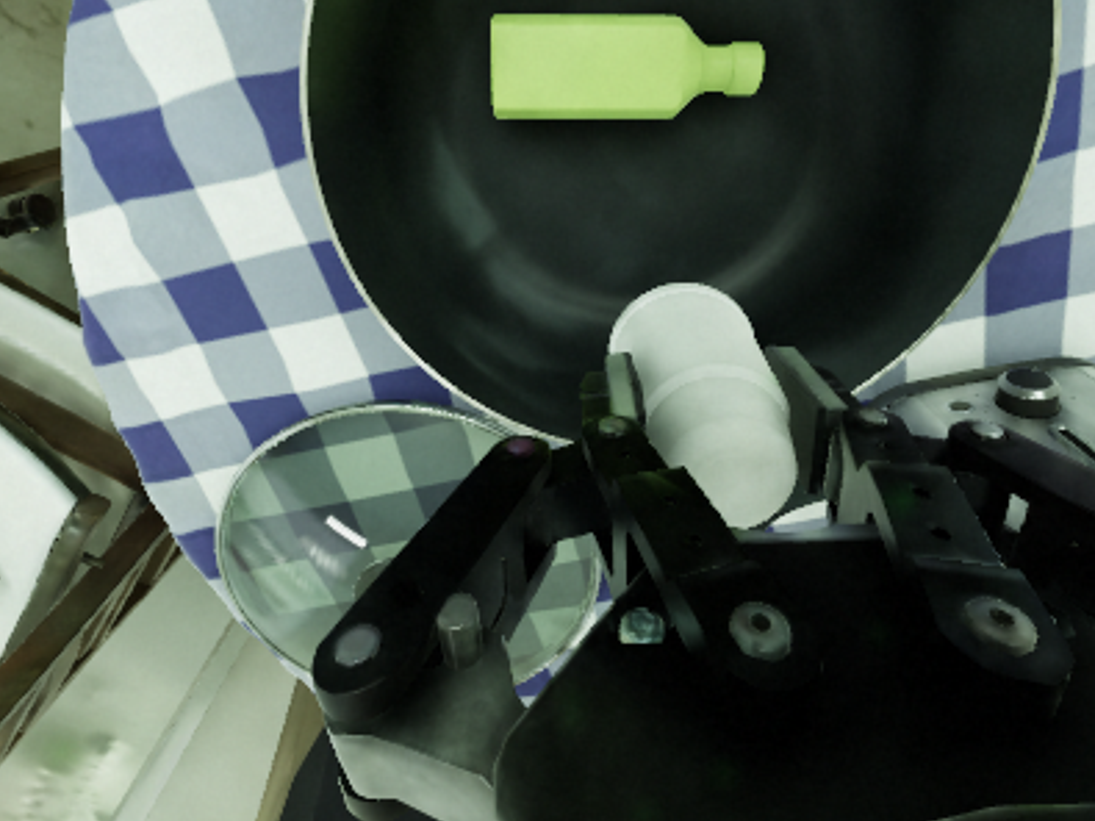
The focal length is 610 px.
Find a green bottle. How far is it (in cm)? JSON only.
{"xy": [536, 81], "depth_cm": 26.0}
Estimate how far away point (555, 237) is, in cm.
31.7
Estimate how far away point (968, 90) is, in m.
0.23
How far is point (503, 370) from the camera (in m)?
0.27
